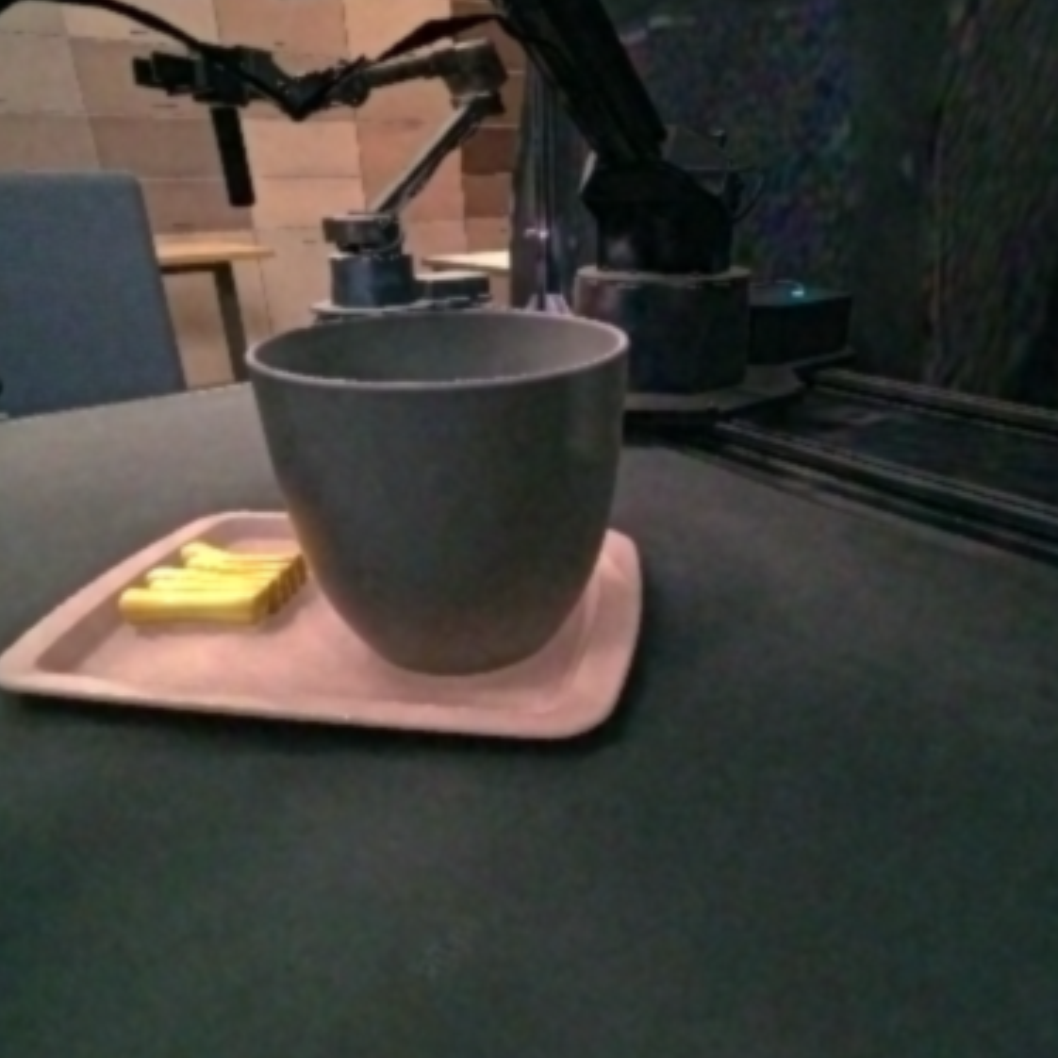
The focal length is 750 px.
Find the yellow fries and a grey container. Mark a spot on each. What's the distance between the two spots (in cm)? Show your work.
Yellow fries: at (247, 595), depth ≈ 28.7 cm
Grey container: at (493, 468), depth ≈ 20.6 cm
Offset across the image ≈ 10.9 cm
Depth offset = 28.7 - 20.6 = 8.1 cm
Distance = sqrt(offset across the image^2 + depth offset^2) = sqrt(10.9^2 + 8.1^2) = 13.6 cm
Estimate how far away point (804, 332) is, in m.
0.592
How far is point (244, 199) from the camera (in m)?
0.796
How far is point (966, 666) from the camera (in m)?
0.265
